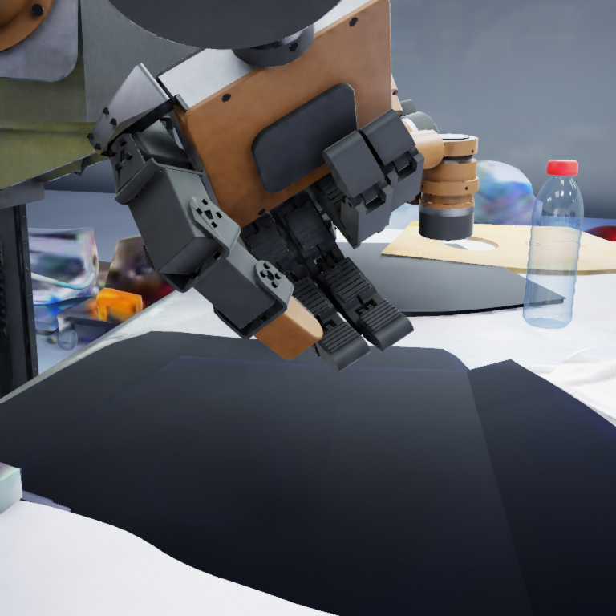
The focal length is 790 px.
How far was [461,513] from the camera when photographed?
57.4 cm

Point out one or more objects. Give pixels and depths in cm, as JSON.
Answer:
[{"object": "water bottle", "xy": [551, 284], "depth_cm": 105.6}, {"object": "tan template", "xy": [413, 245], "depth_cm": 159.1}]

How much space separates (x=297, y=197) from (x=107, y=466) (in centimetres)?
28.2

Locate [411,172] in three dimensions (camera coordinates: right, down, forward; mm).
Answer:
(62, -82, 475)

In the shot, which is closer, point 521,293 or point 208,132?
point 208,132

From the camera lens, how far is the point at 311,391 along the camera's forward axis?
2.651 feet

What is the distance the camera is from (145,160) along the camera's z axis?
40.3 centimetres

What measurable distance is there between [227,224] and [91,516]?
0.28 metres

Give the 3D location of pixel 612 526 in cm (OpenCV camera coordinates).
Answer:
(20.2, 14.5, 52.0)

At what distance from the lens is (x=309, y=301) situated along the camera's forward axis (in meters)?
0.50

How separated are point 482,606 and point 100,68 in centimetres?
68.0

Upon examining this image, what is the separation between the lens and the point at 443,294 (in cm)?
121.5

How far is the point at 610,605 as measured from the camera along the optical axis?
449mm

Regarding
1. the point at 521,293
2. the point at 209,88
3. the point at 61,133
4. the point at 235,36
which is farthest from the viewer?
the point at 521,293

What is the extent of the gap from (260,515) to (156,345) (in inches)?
16.52

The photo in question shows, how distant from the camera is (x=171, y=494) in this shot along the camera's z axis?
1.961 ft

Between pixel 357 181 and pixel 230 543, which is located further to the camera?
pixel 230 543

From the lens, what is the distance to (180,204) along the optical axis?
1.287 feet
